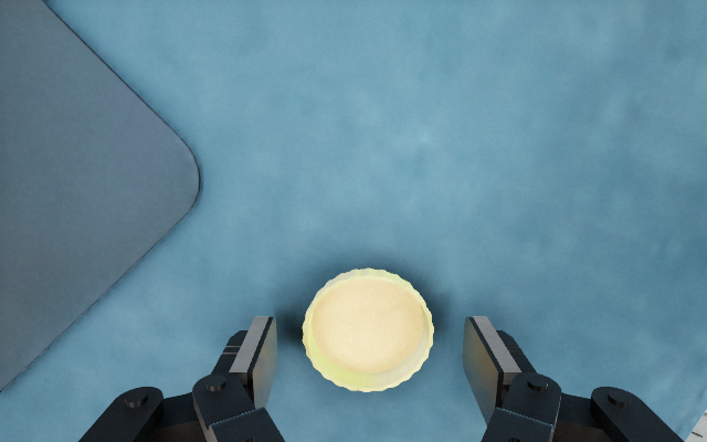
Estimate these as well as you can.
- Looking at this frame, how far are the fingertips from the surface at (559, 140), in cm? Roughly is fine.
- 10 centimetres
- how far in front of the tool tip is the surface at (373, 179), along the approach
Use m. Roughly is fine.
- 0.01 metres
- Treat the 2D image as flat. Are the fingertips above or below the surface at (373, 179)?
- below
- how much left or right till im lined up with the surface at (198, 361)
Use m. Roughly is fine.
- 0.07 metres left
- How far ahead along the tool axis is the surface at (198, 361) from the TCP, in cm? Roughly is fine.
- 1 centimetre
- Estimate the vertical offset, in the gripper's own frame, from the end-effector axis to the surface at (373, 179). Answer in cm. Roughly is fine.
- 6 centimetres up
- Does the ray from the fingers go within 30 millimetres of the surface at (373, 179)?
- no
